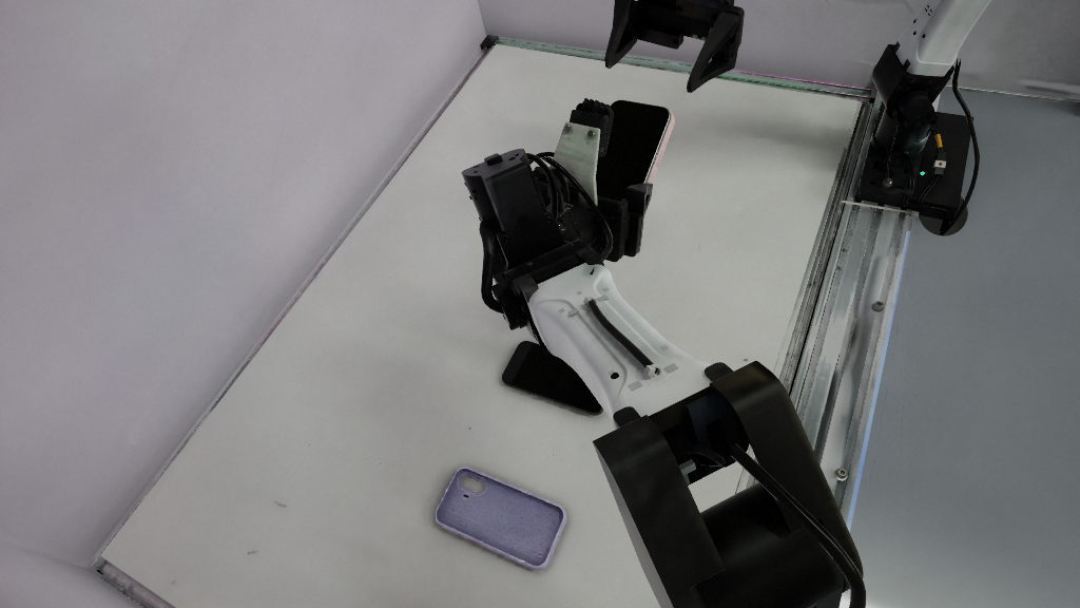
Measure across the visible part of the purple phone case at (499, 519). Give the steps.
Physical size ≈ 7.7 cm
Opposite edges: (487, 548), (514, 485)
Size in the image = √((514 − 487)² + (548 − 485)²) = 69 px
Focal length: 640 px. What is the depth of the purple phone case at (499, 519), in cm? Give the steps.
Distance = focal length × physical size / size in the image = 640 × 7.7 / 69 = 71.4 cm
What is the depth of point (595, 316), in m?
0.394
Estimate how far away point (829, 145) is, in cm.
101.6
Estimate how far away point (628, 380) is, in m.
0.337
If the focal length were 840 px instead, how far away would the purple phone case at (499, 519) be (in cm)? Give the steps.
Distance = focal length × physical size / size in the image = 840 × 7.7 / 69 = 93.7 cm
